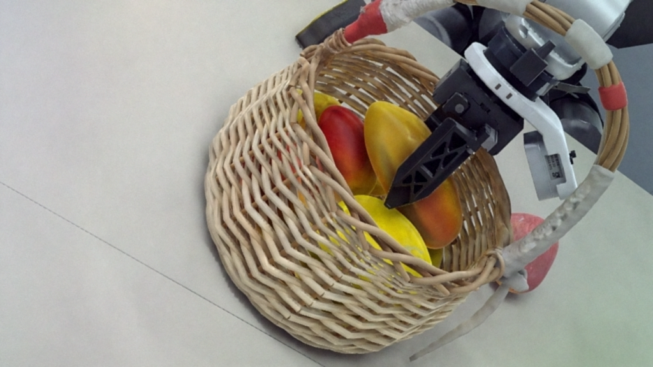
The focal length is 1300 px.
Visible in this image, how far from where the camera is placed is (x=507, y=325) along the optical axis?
104.0 cm

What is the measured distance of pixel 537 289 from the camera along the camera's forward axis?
109.2 centimetres

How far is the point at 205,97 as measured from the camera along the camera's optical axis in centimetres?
94.1

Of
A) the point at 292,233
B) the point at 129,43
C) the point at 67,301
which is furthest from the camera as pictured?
the point at 129,43

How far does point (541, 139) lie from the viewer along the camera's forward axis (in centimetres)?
88.1

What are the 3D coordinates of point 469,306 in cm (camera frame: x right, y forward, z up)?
(11.2, 102.0, -9.6)

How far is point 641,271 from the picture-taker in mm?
1214

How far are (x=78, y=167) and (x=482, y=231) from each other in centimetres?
30.0

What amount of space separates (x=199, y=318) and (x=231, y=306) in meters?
0.03

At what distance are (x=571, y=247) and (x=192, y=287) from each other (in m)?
0.44

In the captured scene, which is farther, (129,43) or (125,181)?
(129,43)

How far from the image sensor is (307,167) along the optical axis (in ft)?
2.69

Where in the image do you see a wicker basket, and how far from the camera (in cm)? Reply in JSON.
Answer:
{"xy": [287, 302], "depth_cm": 84.7}

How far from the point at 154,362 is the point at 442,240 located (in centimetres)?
23.2

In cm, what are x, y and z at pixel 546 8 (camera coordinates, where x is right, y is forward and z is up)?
(13.3, 78.8, 10.6)

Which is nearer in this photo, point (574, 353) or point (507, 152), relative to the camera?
point (574, 353)

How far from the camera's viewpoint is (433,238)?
91.1cm

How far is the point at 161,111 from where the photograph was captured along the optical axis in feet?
2.97
